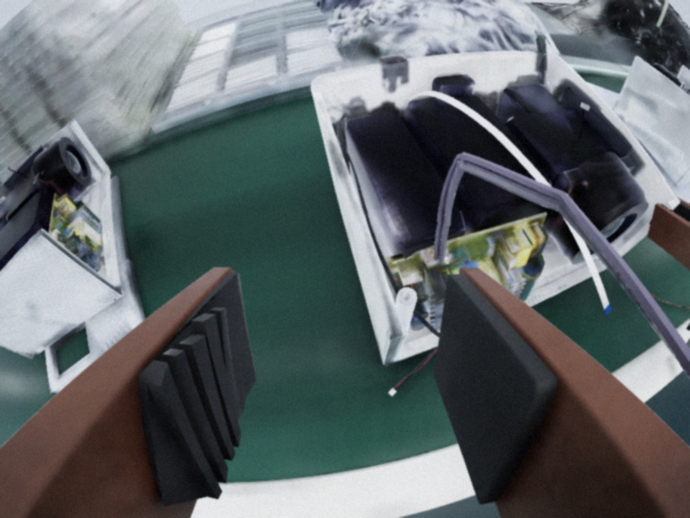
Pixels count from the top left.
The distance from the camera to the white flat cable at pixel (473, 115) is 17.4 centimeters.
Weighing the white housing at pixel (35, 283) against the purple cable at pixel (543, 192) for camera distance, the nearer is the purple cable.
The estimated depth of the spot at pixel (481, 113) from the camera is 20.1 centimeters.
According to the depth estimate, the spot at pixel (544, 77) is 21.4 centimeters from the camera.
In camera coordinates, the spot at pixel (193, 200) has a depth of 32.0 centimeters.
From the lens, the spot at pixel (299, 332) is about 23.9 centimeters away.
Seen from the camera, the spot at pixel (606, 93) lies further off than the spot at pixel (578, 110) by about 17.2 centimeters.
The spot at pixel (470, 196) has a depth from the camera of 16.7 centimeters.
